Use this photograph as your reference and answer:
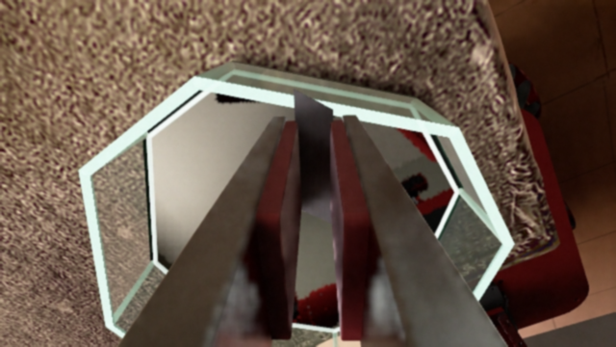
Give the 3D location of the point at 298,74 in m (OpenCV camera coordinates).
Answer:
(-0.003, -0.037, 0.110)

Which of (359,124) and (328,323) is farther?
(328,323)

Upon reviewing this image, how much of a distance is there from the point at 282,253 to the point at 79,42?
4.86 inches

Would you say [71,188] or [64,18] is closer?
[64,18]

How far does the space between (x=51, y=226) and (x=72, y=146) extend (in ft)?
0.166

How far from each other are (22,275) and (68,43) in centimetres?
13.5

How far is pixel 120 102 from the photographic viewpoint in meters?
0.120

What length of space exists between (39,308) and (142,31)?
177 mm

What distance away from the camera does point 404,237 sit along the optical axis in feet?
0.099

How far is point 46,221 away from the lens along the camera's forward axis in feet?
0.480

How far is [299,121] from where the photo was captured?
0.070 m

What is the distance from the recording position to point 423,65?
0.365ft

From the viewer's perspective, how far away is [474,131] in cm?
12.2

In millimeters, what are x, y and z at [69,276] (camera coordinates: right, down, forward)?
(-131, 56, 163)

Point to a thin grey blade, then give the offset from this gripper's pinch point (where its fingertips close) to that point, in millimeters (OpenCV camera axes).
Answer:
(313, 200), offset (0, 10, 2)

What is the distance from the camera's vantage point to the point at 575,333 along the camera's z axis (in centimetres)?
121.3

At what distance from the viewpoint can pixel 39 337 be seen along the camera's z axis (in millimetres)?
187

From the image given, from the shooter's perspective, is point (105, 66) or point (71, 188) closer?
point (105, 66)
